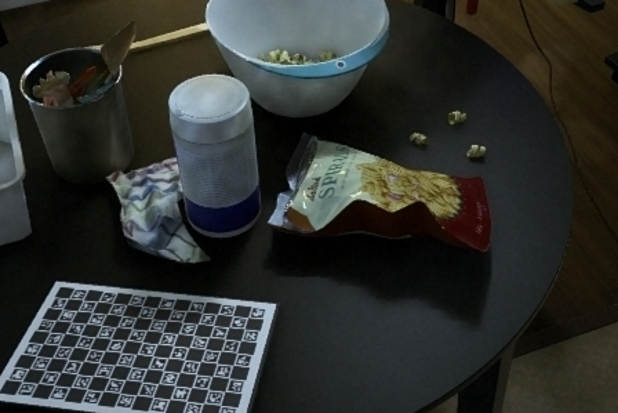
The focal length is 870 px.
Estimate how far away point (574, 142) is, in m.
2.523
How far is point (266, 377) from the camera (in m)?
1.051
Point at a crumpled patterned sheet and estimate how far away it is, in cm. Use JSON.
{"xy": [157, 223], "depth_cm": 122.0}
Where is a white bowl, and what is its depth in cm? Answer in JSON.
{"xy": [240, 14], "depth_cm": 146.5}
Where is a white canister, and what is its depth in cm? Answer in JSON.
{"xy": [218, 189], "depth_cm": 115.9}
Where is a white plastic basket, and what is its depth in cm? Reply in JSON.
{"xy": [0, 178], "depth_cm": 132.4}
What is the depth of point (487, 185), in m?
1.291
